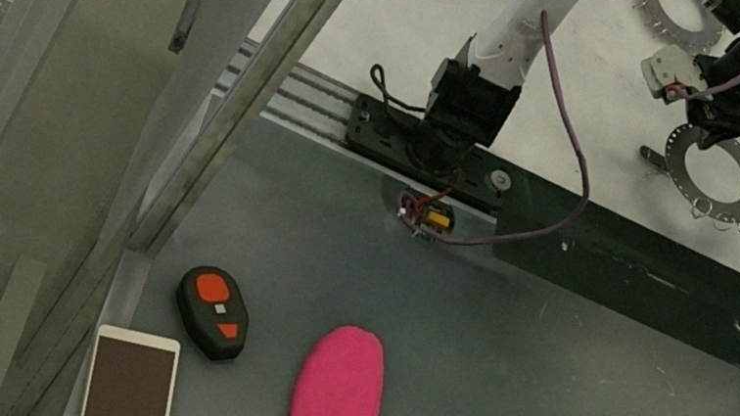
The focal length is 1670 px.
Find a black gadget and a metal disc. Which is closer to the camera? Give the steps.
Black gadget: pixel (209, 320), depth ≈ 160.7 cm
Metal disc: pixel (694, 194), depth ≈ 193.6 cm
Comparison: 160.7 < 193.6
Answer: black gadget
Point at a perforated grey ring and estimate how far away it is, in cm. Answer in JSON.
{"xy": [701, 35], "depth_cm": 222.8}
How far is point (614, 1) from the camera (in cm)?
220.4
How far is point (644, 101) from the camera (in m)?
2.128
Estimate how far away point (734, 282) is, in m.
2.027
